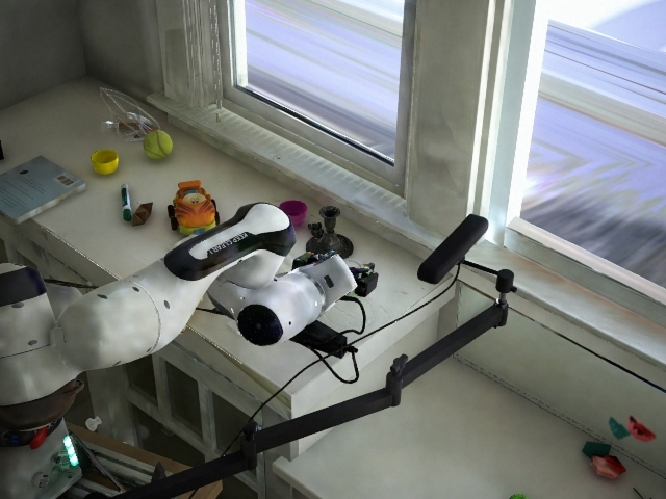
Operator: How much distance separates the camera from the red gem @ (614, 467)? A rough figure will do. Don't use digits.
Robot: One hundred eighty-nine centimetres
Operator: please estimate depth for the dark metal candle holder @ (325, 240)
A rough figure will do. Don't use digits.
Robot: Two hundred five centimetres
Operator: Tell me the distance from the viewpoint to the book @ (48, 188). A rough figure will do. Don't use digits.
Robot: Two hundred twenty-one centimetres
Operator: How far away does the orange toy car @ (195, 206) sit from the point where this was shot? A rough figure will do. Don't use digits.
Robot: Two hundred nine centimetres
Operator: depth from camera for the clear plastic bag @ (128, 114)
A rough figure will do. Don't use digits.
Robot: Two hundred thirty-three centimetres
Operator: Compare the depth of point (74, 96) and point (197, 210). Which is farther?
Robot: Point (74, 96)
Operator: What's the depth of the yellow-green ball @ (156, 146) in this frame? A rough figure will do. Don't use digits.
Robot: Two hundred twenty-nine centimetres
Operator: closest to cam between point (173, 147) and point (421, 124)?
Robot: Point (421, 124)
